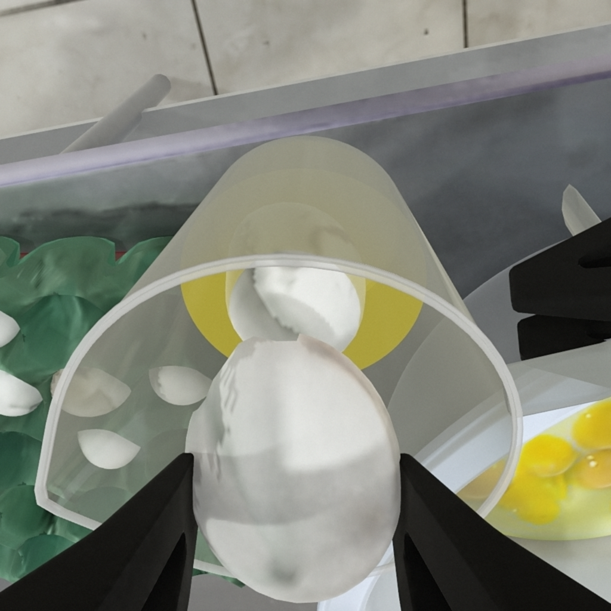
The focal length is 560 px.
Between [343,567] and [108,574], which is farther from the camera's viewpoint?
[343,567]

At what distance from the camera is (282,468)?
0.088m

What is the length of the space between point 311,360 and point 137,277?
21.1cm

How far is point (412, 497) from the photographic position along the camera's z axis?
93mm

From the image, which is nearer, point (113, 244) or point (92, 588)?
point (92, 588)

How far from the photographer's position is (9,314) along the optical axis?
288mm

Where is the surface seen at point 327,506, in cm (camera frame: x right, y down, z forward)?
(0.3, 3.2, 8.8)

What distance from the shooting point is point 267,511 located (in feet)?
0.291

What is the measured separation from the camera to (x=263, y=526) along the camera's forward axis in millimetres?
90

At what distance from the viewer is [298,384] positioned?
0.311 ft

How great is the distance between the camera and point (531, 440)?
40.3 centimetres

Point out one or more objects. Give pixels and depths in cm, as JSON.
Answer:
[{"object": "white eggshell", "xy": [302, 412], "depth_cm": 9.2}]

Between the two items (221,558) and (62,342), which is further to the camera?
(62,342)

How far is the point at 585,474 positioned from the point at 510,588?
41.2 cm

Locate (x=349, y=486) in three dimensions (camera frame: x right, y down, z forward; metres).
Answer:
(0.007, 0.029, 0.091)

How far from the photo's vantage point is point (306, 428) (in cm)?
9.0

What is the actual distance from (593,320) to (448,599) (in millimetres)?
84

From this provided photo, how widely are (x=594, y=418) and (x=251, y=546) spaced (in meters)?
0.367
